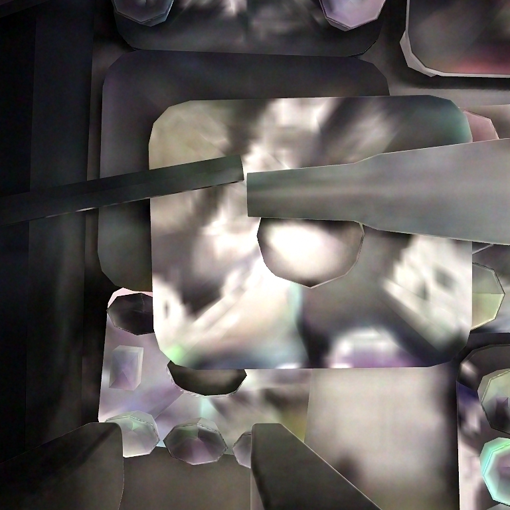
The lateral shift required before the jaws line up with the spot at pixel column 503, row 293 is 0.05 metres right.
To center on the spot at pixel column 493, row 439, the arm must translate right.
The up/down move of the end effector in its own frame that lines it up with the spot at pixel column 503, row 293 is 0.02 metres up.
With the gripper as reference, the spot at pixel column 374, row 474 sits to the right.
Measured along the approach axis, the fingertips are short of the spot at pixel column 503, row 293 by 0.01 metres.
